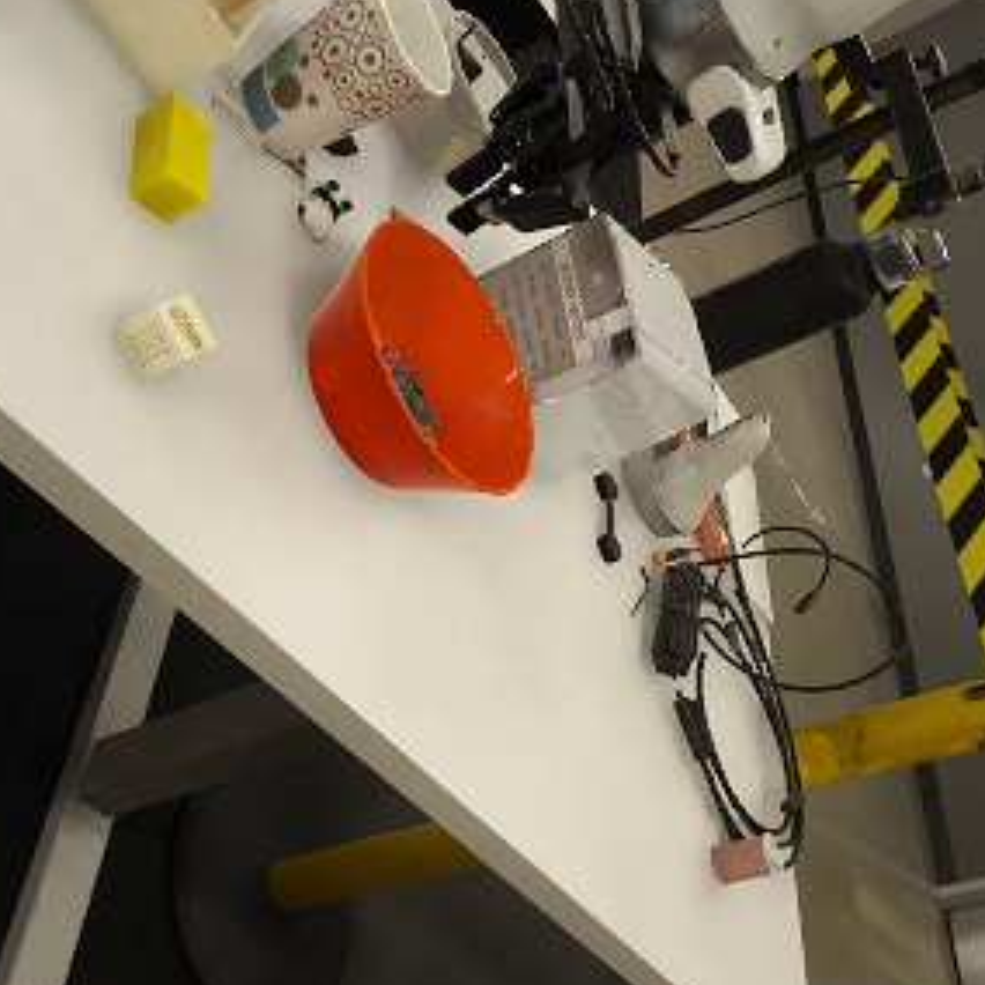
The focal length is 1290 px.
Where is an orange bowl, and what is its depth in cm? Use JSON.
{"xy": [400, 293], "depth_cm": 81.8}
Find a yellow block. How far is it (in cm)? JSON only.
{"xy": [157, 189], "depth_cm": 66.2}
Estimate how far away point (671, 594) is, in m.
1.053
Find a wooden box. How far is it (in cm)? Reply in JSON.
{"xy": [189, 43], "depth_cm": 69.3}
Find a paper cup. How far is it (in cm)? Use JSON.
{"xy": [293, 88], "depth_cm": 77.3}
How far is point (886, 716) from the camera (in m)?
1.268
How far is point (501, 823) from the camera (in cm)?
74.8
